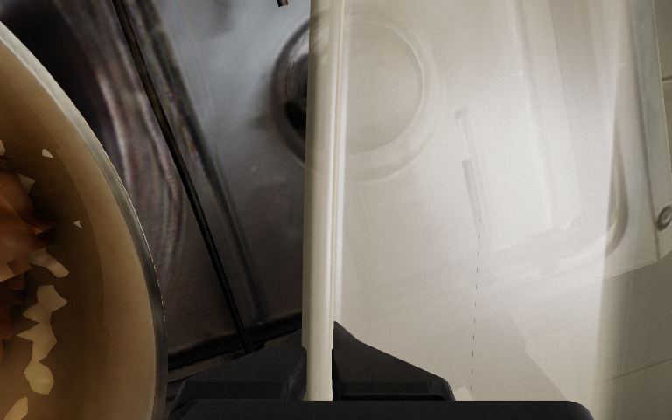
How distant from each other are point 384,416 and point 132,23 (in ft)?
0.81

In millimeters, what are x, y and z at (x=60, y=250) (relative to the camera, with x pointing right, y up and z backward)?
(-117, -17, -270)

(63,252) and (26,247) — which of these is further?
(63,252)

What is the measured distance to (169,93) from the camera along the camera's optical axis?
0.996ft

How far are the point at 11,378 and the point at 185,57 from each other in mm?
167

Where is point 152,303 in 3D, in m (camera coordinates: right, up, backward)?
(-0.061, -0.031, -0.211)

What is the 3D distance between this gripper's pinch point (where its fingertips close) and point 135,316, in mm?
87

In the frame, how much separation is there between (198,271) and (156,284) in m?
0.12

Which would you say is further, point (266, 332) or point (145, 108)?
point (266, 332)

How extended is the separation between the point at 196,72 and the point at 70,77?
0.189 feet

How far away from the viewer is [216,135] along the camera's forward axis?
1.025ft

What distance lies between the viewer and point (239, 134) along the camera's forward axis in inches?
12.37

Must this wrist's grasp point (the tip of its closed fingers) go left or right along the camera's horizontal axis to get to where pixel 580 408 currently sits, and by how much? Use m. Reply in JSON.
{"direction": "right", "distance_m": 0.043}

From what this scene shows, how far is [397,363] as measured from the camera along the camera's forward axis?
12.4 cm

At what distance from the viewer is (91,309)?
0.27 m

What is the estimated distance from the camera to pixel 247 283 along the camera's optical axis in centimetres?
33.7

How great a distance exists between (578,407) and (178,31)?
0.25 metres

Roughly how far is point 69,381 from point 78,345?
1.7cm

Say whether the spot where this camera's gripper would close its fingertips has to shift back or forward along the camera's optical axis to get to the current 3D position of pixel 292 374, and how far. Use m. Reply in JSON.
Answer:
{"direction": "back", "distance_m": 0.070}

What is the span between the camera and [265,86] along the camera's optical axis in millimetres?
309

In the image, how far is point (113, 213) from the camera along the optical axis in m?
0.22

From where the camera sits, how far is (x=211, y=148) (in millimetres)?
314

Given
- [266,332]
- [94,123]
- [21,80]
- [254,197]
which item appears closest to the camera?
[21,80]

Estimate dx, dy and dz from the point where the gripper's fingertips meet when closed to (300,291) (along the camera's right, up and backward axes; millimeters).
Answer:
(-15, -6, -157)

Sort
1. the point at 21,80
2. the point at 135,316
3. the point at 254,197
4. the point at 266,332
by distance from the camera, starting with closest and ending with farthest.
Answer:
1. the point at 21,80
2. the point at 135,316
3. the point at 254,197
4. the point at 266,332

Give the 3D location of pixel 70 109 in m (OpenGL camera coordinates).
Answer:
(-0.080, 0.030, -0.191)
